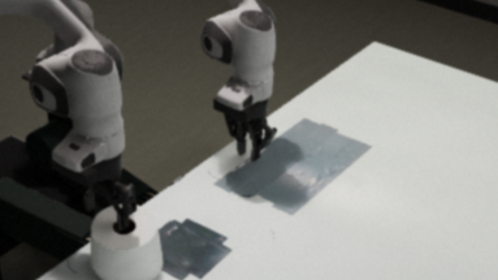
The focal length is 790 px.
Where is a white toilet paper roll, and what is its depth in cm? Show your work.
Location: (143, 262)
Endpoints: (91, 247), (161, 247)
Size in pixels = 161 - 91 = 70 px
Real size ≈ 13.1 cm
Depth = focal length · real size / size in pixels = 790 · 13.1 / 70 = 147.8 cm
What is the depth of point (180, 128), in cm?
331.2
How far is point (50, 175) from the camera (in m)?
2.33
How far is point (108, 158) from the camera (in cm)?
138.6
